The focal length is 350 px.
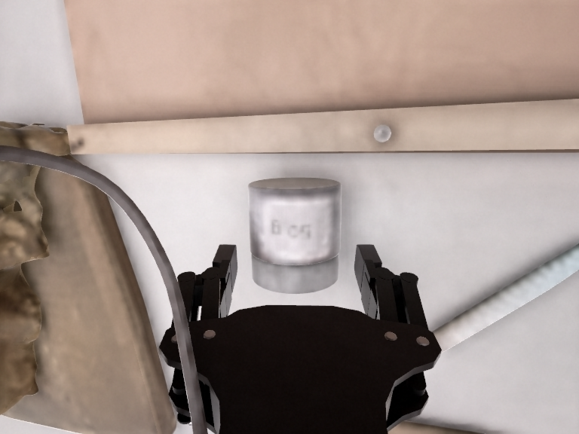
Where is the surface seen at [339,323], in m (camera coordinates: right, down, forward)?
(0.017, 0.037, 0.123)

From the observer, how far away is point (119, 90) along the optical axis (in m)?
0.25

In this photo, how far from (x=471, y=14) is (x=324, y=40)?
7.1 cm

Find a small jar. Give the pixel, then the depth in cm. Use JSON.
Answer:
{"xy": [301, 207], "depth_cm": 17.0}

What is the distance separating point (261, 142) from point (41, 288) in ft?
0.79

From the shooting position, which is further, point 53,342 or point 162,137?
point 53,342

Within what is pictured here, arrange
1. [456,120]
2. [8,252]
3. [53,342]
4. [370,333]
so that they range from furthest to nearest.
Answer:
[53,342]
[8,252]
[456,120]
[370,333]

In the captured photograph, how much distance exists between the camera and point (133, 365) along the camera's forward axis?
0.911ft

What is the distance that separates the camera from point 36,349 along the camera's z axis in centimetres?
32.1

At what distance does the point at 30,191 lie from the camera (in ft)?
0.85

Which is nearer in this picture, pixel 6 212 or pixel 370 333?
pixel 370 333

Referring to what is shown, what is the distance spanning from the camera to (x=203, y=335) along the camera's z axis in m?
0.12

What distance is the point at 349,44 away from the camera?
0.19 meters

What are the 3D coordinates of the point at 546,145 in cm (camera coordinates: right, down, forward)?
(11.0, -3.1, 15.2)

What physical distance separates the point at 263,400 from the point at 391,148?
129 mm

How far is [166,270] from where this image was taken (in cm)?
8.7

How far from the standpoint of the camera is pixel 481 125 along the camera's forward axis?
0.523 feet

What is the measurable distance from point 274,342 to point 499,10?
0.17 meters
